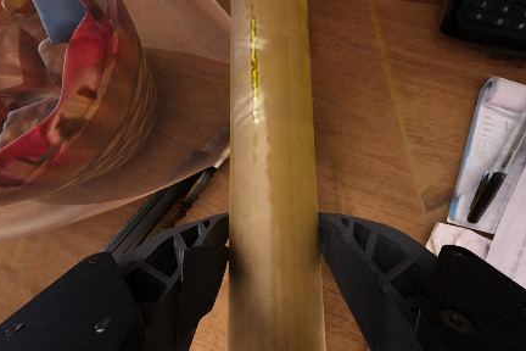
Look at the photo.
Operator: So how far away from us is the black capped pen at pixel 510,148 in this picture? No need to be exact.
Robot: 16 cm.
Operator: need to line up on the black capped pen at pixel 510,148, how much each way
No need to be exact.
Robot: 17 cm right, then 3 cm up.
